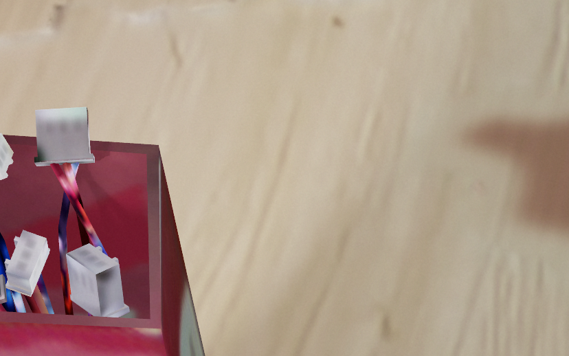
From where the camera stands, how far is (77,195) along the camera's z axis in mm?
538

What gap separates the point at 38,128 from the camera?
1.748 ft

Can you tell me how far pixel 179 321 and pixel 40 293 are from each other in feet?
0.08

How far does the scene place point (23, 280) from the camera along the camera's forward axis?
1.706 feet

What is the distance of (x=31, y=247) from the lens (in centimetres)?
52.1

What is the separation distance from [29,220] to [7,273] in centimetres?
3.3

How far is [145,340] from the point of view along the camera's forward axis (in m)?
0.51

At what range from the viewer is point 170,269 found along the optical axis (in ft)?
1.75

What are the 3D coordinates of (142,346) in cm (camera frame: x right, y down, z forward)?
(-2.4, 2.8, 50.8)

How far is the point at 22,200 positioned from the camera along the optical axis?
1.798 ft

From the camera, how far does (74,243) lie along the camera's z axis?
0.55m

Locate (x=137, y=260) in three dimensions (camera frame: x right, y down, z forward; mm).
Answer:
(-27, 15, 554)

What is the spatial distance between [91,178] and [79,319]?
41 mm

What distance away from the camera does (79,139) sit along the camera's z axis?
533 millimetres

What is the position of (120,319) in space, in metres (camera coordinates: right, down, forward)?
(-0.027, 0.024, 0.507)
